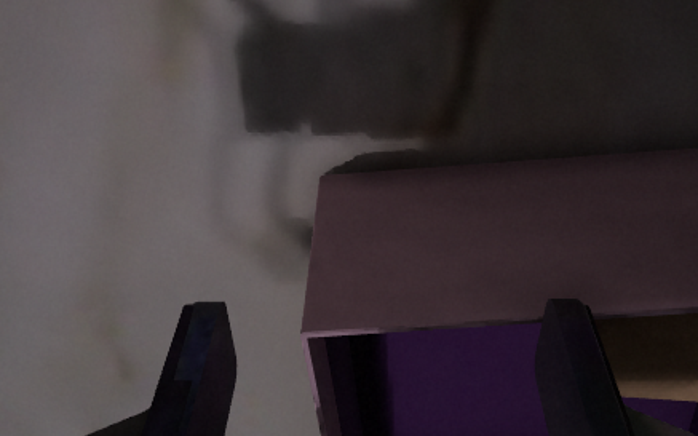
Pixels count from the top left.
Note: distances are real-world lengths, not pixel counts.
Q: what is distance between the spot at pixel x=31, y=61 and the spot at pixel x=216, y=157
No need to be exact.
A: 2 in.
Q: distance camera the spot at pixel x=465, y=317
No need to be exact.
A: 6 in.
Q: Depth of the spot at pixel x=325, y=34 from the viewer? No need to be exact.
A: 7 in.
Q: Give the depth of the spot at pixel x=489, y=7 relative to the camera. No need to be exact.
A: 7 in.
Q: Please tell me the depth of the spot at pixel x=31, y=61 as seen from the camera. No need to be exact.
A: 8 in.
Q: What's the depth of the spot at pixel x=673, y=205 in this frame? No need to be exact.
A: 7 in.
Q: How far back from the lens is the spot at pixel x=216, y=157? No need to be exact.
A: 8 in.
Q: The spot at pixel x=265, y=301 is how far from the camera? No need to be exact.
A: 9 in.
